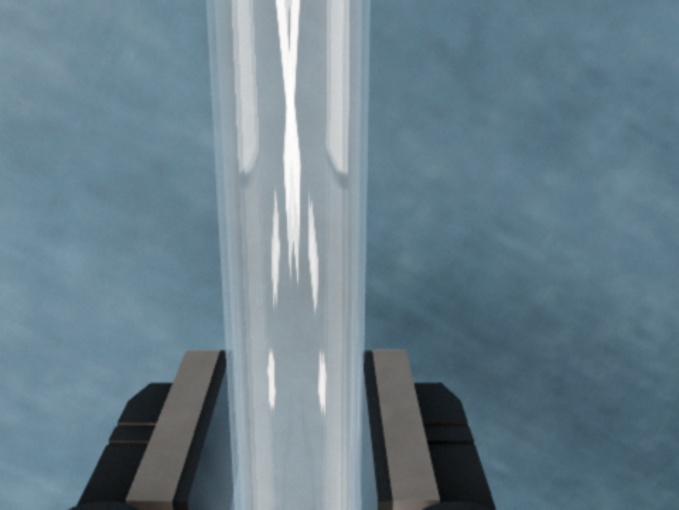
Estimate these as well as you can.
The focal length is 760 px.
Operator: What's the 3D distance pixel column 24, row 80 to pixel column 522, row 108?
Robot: Approximately 4.4 inches.
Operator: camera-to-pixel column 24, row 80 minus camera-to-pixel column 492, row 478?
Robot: -1.6 inches.
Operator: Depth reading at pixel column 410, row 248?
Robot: Roughly 7.3 inches from the viewpoint.
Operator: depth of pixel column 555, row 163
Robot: The camera is 7.1 inches from pixel column 555, row 163.
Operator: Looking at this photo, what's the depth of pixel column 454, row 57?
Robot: I'd estimate 6.7 inches.
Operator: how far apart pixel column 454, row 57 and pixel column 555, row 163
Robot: Just about 1.4 inches.
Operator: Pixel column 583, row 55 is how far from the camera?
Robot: 6.7 inches from the camera.
